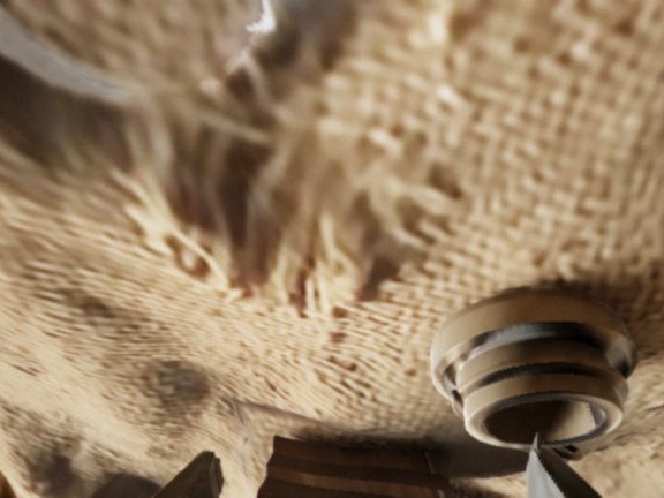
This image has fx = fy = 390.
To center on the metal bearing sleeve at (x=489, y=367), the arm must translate right.
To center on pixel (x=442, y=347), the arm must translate right.
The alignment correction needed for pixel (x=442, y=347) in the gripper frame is 1.8 centimetres right and 1.8 centimetres up.
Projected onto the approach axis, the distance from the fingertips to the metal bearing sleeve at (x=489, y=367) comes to 1.3 centimetres.
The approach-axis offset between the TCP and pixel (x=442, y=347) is 2.2 centimetres.
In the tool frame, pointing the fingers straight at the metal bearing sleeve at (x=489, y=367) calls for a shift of 2.8 centimetres right and 1.9 centimetres up.
